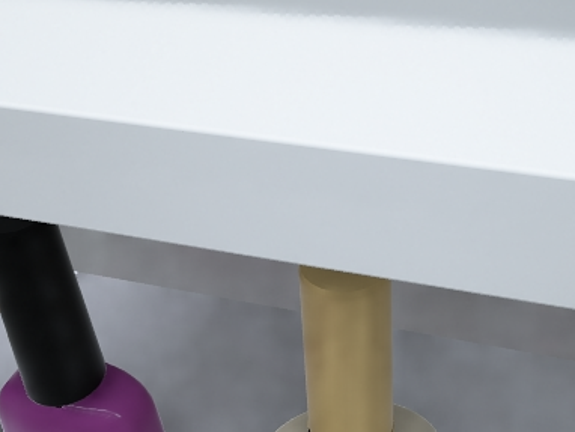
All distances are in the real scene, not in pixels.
Question: Distance, pixel (x=139, y=110) to pixel (x=181, y=39)?
Answer: 2 centimeters

Question: Which is nearest the camera out of pixel (x=467, y=316) and pixel (x=378, y=328)?
Answer: Pixel (x=378, y=328)

Question: Please give distance of pixel (x=494, y=169) from pixel (x=467, y=316).
Answer: 16 centimeters

Question: Report the point-to-point distance between pixel (x=378, y=328) and pixel (x=518, y=71).
Answer: 6 centimeters

Question: How far does pixel (x=181, y=39) lie from the point of view of this shot?
Answer: 10 centimeters

Question: So how far away from us is pixel (x=539, y=44) in this picture?
Answer: 9 centimeters

Question: If I'm looking through this camera, how far away is pixel (x=494, y=169)?
Answer: 7 centimeters

